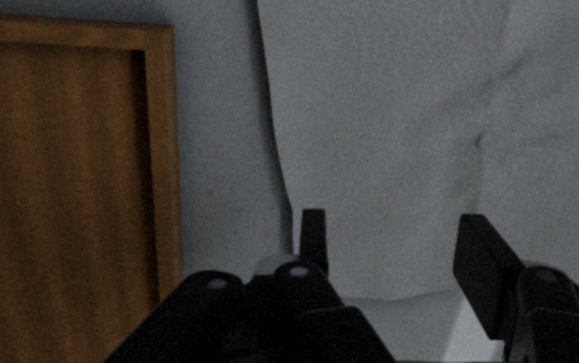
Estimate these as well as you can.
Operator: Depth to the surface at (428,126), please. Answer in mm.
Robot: roughly 265 mm
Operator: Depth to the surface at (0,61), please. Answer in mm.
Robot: roughly 253 mm
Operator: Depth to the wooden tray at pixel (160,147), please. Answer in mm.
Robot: roughly 250 mm
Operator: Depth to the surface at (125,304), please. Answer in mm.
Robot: roughly 302 mm
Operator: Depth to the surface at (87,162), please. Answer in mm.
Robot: roughly 271 mm
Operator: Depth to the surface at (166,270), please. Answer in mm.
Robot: roughly 274 mm
